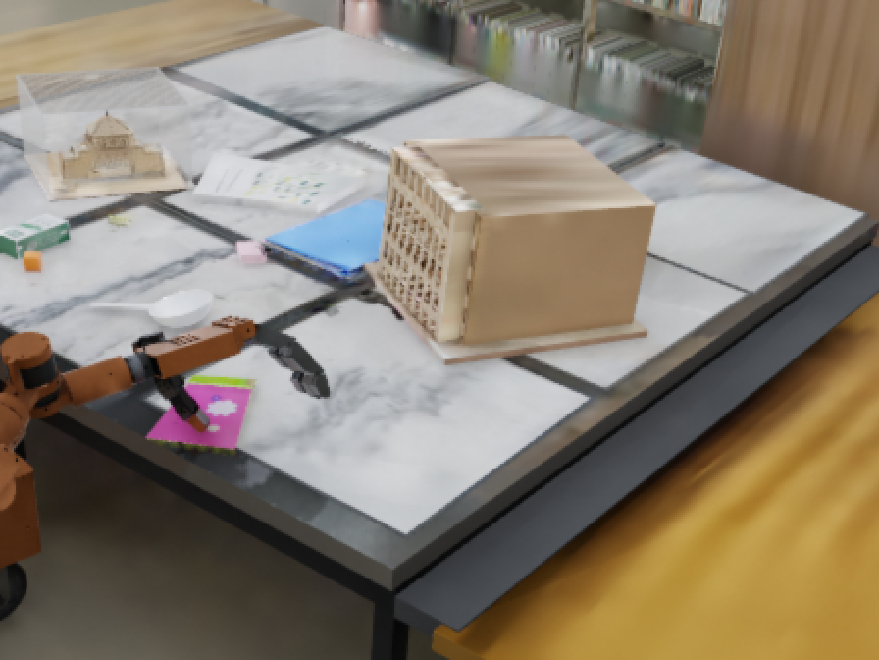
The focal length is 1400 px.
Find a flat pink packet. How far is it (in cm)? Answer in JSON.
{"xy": [220, 397], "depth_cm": 229.0}
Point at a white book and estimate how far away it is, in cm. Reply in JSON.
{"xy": [244, 189], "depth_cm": 297.3}
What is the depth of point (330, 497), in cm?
210.0
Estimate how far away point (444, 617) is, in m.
1.97
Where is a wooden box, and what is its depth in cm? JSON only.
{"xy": [499, 228], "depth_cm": 239.8}
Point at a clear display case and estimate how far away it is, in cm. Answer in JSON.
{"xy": [71, 156], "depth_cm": 283.9}
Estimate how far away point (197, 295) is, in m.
2.53
